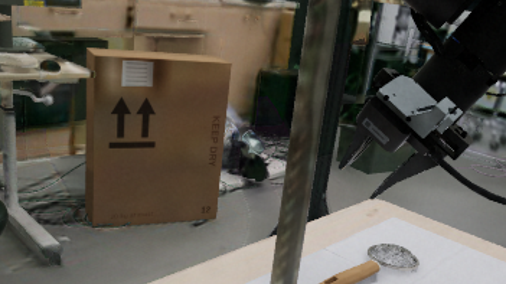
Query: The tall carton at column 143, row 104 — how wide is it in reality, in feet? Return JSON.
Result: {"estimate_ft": 1.7}
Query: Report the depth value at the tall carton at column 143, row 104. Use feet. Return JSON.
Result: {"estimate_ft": 6.7}
